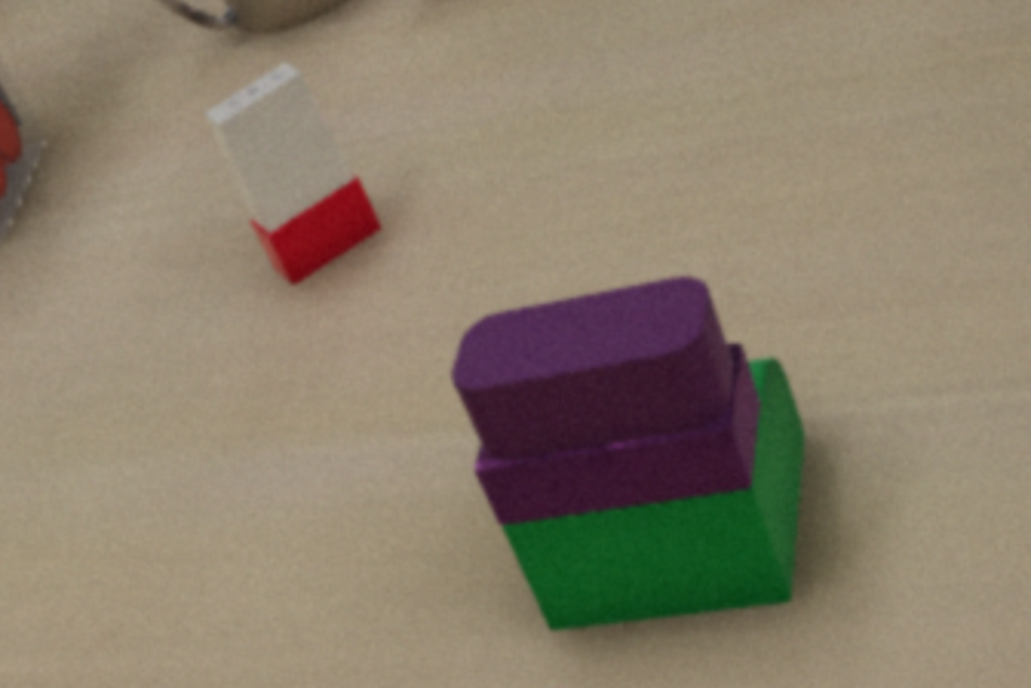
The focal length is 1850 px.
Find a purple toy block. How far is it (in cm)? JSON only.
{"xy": [569, 443], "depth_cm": 42.8}
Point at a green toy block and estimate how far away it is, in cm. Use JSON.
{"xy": [667, 551], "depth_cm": 44.4}
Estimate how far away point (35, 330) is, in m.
0.703
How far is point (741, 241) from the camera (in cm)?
56.5
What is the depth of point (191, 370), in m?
0.637
